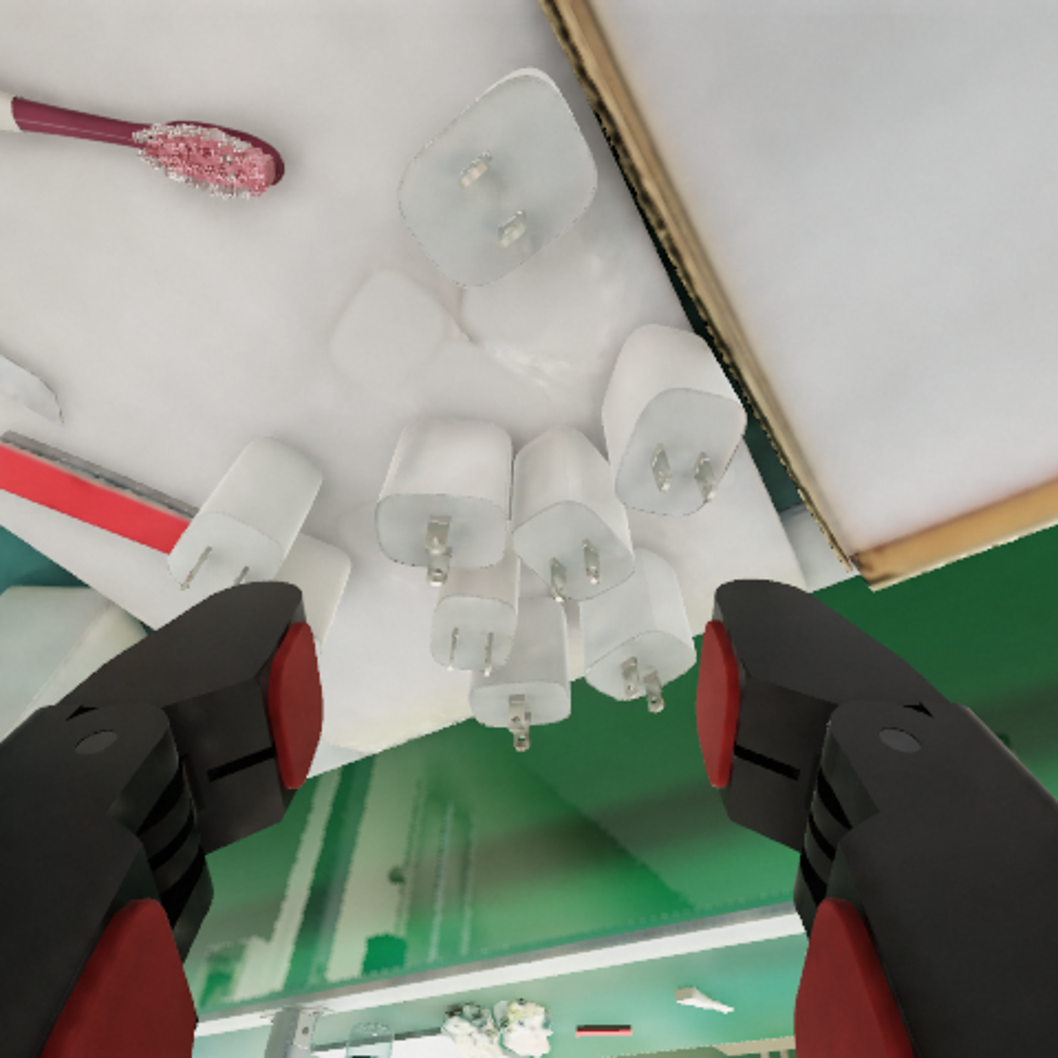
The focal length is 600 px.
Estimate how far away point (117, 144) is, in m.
0.159
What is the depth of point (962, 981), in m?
0.064
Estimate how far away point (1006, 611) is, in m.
0.304
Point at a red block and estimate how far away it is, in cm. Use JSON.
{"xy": [47, 468], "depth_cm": 22.1}
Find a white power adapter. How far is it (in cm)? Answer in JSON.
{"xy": [433, 479], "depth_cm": 18.3}
